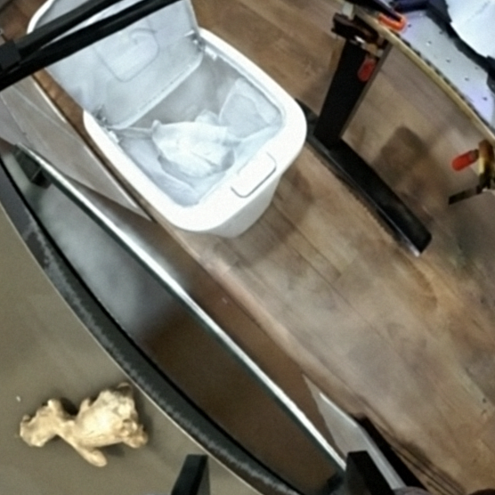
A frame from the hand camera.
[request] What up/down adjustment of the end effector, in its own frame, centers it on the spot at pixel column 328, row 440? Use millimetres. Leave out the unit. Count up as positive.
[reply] -89
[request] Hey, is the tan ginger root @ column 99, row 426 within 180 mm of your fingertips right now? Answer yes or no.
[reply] yes
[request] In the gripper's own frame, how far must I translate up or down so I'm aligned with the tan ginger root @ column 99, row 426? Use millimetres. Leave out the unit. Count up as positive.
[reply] -14
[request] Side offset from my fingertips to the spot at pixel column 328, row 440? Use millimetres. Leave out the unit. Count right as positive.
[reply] 63
